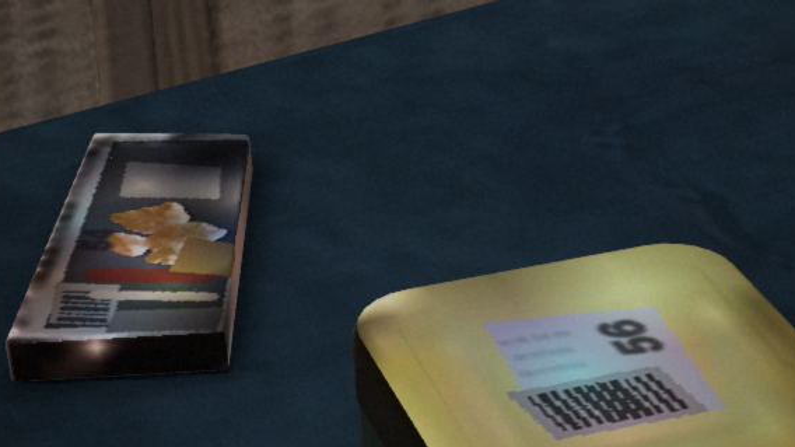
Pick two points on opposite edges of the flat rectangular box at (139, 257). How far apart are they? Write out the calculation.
Physical span ≈ 4.2 cm
Opposite edges: (42, 256), (242, 259)
Span in pixels = √((242 - 42)² + (259 - 256)²) = 200 px
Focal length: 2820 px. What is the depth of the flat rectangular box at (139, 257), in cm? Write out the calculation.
Depth = focal length · physical span / span in pixels = 2820 · 4.2 / 200 = 59.2 cm
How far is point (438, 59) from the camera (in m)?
0.699
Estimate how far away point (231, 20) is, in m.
1.590
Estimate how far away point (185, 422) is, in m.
0.562
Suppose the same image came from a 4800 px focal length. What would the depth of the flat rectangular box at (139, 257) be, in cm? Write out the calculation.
Depth = focal length · physical span / span in pixels = 4800 · 4.2 / 200 = 100.8 cm
